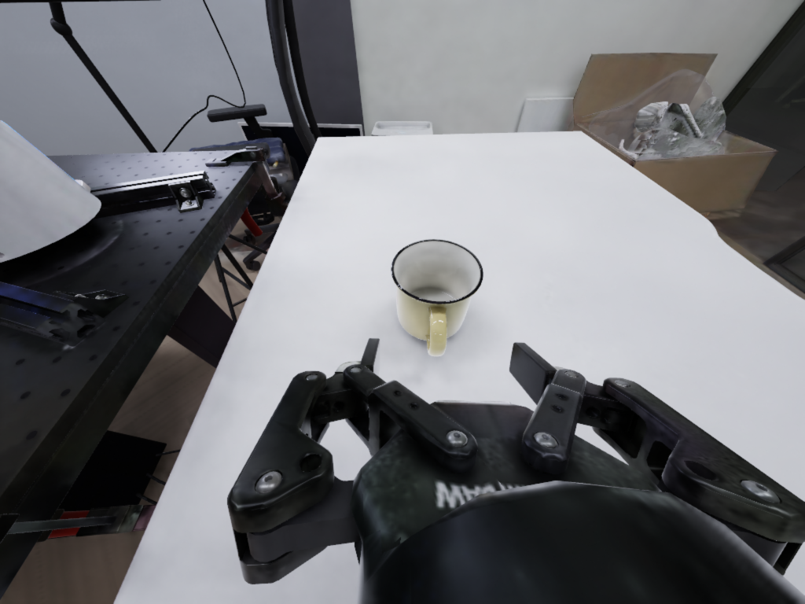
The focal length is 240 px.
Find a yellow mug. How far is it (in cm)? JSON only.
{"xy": [422, 286], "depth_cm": 33.6}
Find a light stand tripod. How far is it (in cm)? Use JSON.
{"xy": [57, 11], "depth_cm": 52.6}
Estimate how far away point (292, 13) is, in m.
0.85
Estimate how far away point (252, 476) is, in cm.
6.2
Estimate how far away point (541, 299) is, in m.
0.34
